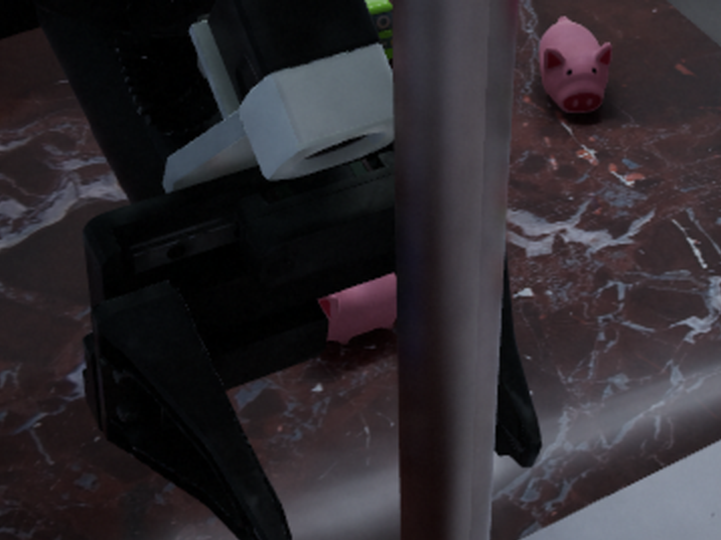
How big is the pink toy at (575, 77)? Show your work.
Physical size ≈ 4.3 cm
Endpoints: (575, 24), (575, 112)
Size in pixels = 112 − 24 = 88 px
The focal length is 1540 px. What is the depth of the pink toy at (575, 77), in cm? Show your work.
Depth = focal length × physical size / size in pixels = 1540 × 4.3 / 88 = 75.2 cm
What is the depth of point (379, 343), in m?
0.611
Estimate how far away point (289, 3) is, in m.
0.359
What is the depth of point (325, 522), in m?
0.552
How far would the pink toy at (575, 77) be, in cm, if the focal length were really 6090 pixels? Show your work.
Depth = focal length × physical size / size in pixels = 6090 × 4.3 / 88 = 297.6 cm
